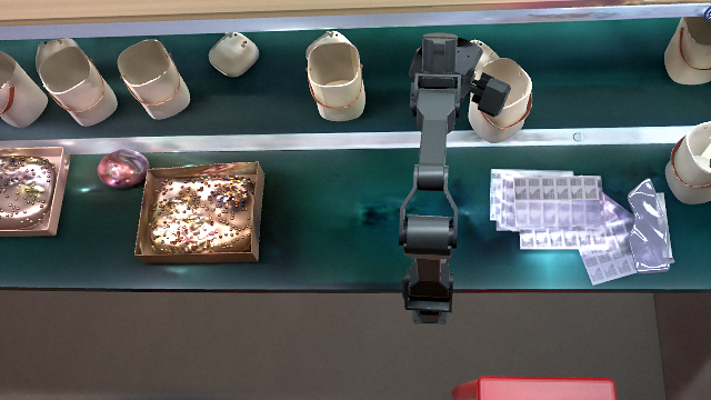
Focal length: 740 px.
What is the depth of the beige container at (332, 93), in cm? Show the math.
Actual size ≈ 16.9 cm
Edges: (330, 42), (340, 120)
Size in pixels = √((340 − 330)² + (120 − 42)²) = 79 px
Depth = focal length × actual size ÷ size in pixels = 740 × 16.9 ÷ 79 = 158.3 cm
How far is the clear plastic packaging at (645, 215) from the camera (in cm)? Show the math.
Actual size ≈ 18.8 cm
Edges: (641, 182), (654, 274)
Size in pixels = √((654 − 641)² + (274 − 182)²) = 93 px
Depth = focal length × actual size ÷ size in pixels = 740 × 18.8 ÷ 93 = 149.6 cm
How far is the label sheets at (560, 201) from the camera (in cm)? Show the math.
Actual size ≈ 16.5 cm
Edges: (514, 201), (599, 201)
Size in pixels = 599 − 514 = 85 px
Depth = focal length × actual size ÷ size in pixels = 740 × 16.5 ÷ 85 = 143.6 cm
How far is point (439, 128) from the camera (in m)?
1.15
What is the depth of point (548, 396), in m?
1.62
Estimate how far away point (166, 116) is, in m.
1.63
